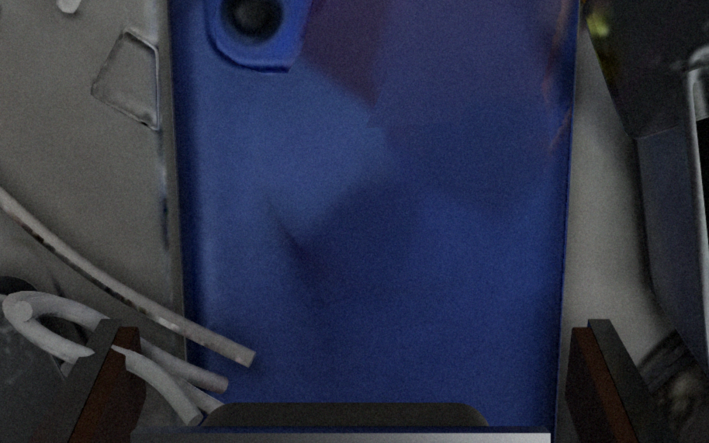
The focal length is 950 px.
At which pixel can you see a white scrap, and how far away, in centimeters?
[67,3], 17.7 centimeters

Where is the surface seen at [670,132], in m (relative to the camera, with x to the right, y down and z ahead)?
(0.052, -0.015, 0.155)

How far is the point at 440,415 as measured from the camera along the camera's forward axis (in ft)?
0.240

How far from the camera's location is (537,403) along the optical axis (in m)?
0.190

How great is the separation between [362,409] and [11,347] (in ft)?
0.422

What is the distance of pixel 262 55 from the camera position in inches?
6.77

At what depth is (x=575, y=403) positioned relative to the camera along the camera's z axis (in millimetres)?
162

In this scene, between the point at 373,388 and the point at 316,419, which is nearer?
the point at 316,419

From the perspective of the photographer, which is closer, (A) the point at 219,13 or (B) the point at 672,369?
(A) the point at 219,13

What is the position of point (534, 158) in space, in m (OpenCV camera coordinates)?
(0.034, -0.012, 0.178)

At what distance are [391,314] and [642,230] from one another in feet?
0.176

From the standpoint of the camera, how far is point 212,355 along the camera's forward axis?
187mm

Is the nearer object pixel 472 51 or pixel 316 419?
pixel 316 419

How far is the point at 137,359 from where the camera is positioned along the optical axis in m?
0.156

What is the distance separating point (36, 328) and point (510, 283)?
8.7cm

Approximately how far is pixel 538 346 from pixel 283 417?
0.122 meters

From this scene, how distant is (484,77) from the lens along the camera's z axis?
17.4 centimetres

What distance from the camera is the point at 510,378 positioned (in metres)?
0.189

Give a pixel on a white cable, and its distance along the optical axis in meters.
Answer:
(32, 226), 0.185 meters
